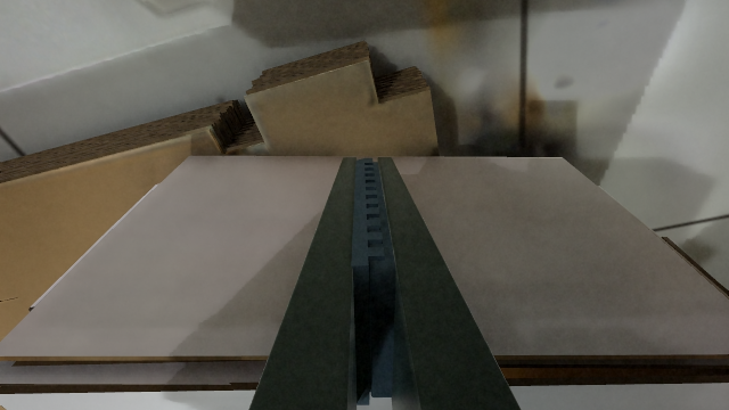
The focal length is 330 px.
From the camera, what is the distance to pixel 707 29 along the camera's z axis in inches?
6.75

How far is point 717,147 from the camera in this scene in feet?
0.693

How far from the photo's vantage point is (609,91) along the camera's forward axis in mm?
189

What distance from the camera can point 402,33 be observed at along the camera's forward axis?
0.558 ft

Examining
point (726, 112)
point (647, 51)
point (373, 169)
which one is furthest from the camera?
point (726, 112)

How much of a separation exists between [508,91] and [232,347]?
0.617 feet

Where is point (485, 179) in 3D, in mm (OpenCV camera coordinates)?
(51, -11, 138)

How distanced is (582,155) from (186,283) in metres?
0.233

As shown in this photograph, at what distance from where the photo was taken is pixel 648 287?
0.089m

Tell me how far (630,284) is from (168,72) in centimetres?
22.3

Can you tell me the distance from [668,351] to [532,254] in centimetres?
3.6

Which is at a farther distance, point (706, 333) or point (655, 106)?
point (655, 106)

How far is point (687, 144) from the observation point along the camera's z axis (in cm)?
20.9

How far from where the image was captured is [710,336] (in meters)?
0.077

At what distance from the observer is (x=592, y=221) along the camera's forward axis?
11.4 cm

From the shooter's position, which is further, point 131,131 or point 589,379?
point 131,131

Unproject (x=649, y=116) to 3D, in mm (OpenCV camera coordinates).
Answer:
(173, -54, 198)
